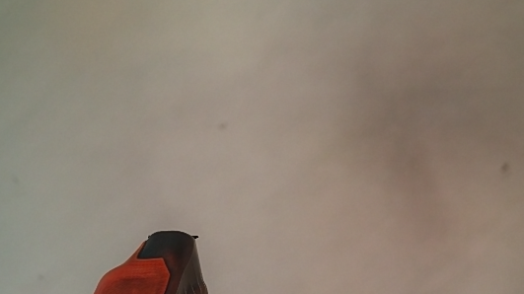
tool tip to point <305, 207>, distance please
A: 4.3 cm
B: 19.1 cm
C: 9.1 cm
A: 4.3 cm
How far is point <263, 264> laterally from where the fingertips are?
A: 2.2 cm right
B: 2.2 cm left
B: 2.2 cm left
Please estimate the fingertips' distance from point <81, 224>.
A: 7.2 cm
B: 73.5 cm
C: 33.9 cm
D: 15.7 cm
A: 7.2 cm
How much more forward travel do the fingers need to be level with point <263, 264>?
A: 5.5 cm
B: 9.9 cm
C: 18.1 cm
D: 3.0 cm
D: 3.0 cm
